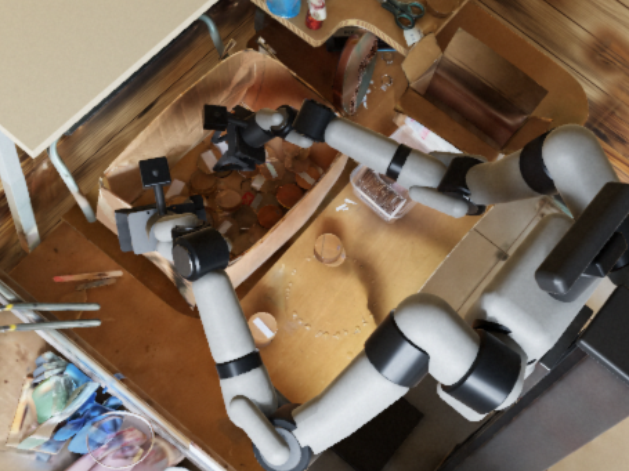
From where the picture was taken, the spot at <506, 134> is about 1.96 m away.
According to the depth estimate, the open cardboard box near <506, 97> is 1.88 m from the camera.
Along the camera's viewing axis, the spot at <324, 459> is 2.26 m out.
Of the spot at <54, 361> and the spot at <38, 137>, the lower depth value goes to the spot at <38, 137>.
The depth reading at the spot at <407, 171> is 1.70 m.
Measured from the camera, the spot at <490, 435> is 1.78 m away.
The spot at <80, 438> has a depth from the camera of 1.54 m.
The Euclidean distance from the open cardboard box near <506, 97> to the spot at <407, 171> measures 0.30 m.
